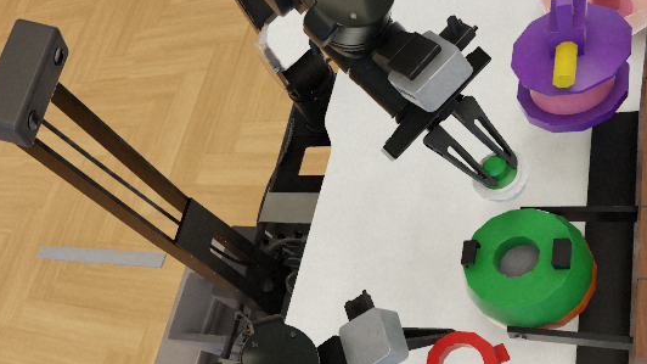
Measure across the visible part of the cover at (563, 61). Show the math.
Real size ≈ 10.1 cm
Endpoints: (545, 94), (597, 4)
Size in pixels = √((597 − 545)² + (94 − 4)²) = 104 px
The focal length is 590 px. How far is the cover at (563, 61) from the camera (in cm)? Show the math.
Distance = focal length × real size ÷ size in pixels = 590 × 10.1 ÷ 104 = 57.3 cm
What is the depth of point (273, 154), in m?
1.851
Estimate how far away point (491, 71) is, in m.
0.766
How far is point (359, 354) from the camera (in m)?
0.437
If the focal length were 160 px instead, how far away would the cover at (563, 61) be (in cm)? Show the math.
Distance = focal length × real size ÷ size in pixels = 160 × 10.1 ÷ 104 = 15.5 cm
